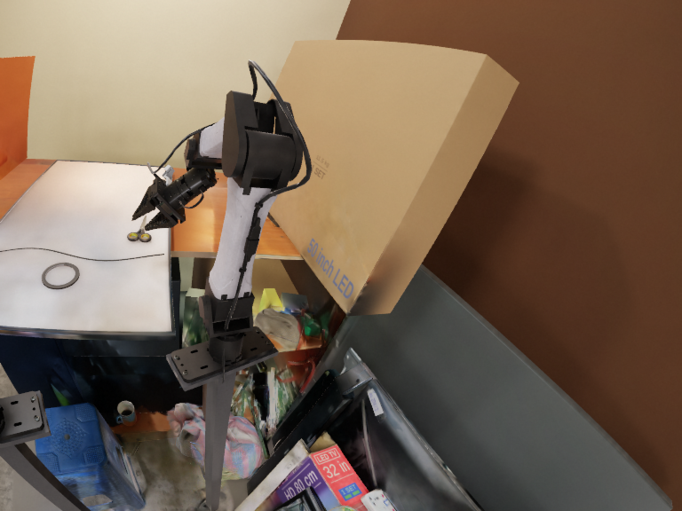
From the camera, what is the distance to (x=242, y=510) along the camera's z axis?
1.015 meters

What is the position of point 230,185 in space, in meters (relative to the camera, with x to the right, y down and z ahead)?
(-0.147, -0.092, 0.401)

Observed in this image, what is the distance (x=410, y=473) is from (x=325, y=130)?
1065 millimetres

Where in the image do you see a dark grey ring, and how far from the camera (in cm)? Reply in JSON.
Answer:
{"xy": [71, 266], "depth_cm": 55.3}

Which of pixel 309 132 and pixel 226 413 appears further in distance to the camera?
pixel 309 132

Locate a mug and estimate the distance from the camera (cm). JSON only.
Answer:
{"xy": [127, 408], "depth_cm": 120.3}

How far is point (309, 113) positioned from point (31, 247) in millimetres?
976

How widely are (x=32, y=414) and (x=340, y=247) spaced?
2.611 ft

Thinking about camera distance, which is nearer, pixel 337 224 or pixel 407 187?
pixel 407 187

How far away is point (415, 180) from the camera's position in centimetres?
68.8

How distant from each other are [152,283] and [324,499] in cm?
74.4

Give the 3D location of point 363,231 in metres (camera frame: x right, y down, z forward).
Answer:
(0.057, -0.059, 0.806)

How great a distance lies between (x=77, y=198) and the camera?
0.792m

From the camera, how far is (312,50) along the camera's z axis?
43.76 inches

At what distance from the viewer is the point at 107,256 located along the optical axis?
2.095 ft

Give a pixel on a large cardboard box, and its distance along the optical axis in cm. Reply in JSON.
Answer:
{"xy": [378, 139], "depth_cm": 78.7}

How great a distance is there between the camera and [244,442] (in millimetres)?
1230

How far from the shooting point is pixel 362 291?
796mm

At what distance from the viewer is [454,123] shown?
24.33 inches

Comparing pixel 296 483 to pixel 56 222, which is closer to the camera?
pixel 56 222
